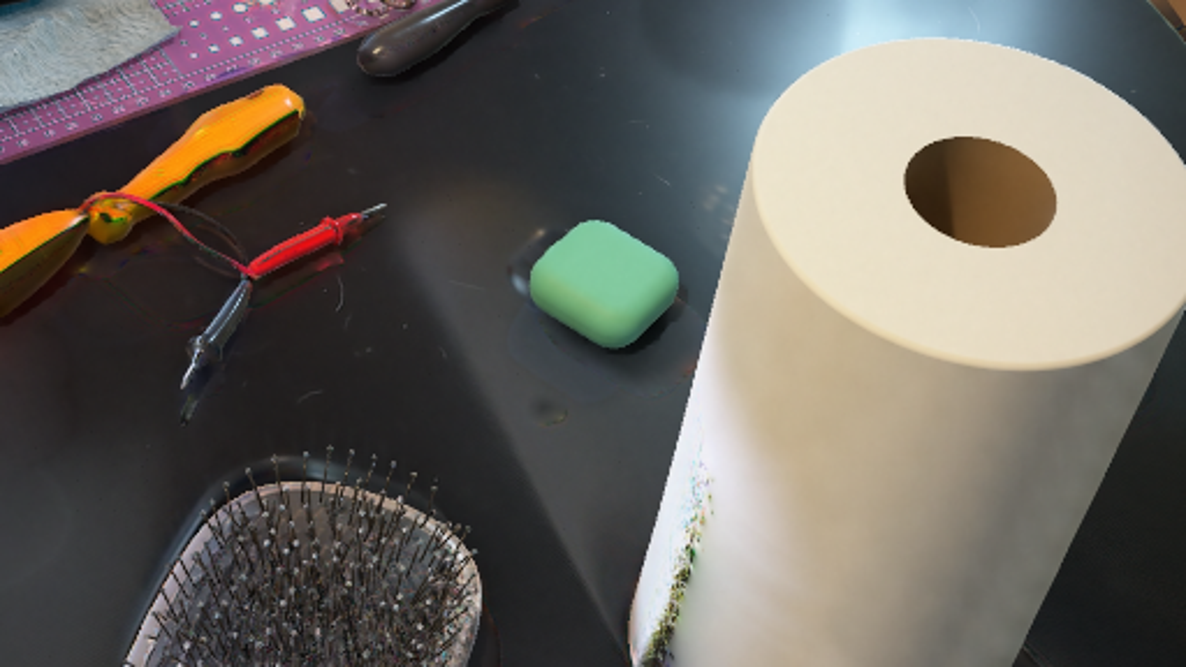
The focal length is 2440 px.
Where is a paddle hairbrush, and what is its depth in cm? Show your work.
Position in the image: (346, 591)
Endpoints: (176, 556), (471, 556)
Size in the image = 471 − 176 = 295 px
Actual size ≈ 9.9 cm
Distance = focal length × actual size ÷ size in the image = 2440 × 9.9 ÷ 295 = 81.9 cm
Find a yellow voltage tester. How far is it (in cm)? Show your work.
Position in the image: (225, 149)
Endpoints: (194, 122), (230, 175)
Size in the image = √((230 − 194)² + (175 − 122)²) = 64 px
Actual size ≈ 2.5 cm
Distance = focal length × actual size ÷ size in the image = 2440 × 2.5 ÷ 64 = 95.3 cm
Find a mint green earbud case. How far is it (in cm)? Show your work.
Position in the image: (615, 290)
Endpoints: (549, 250), (658, 317)
Size in the image = √((658 − 549)² + (317 − 250)²) = 128 px
Actual size ≈ 4.8 cm
Distance = focal length × actual size ÷ size in the image = 2440 × 4.8 ÷ 128 = 91.5 cm
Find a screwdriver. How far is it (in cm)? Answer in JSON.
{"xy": [425, 26], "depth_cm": 99.1}
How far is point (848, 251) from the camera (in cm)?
63.9
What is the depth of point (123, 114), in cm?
96.1
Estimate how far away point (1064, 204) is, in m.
0.659
